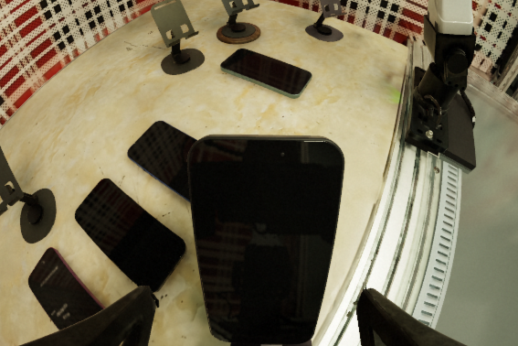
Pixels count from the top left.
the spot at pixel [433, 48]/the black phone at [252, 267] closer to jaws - The black phone at [252, 267].
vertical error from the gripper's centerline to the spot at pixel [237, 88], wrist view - Up: 0.07 m.
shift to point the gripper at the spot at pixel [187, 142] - Left: 0.09 m / up: 0.01 m.
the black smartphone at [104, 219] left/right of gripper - Left.
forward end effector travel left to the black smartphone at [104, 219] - 0.13 m.
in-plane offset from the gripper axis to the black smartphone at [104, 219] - Left: 0.18 m / down: 0.06 m.
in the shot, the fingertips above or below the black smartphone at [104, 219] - Below.
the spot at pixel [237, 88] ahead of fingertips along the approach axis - 0.32 m.
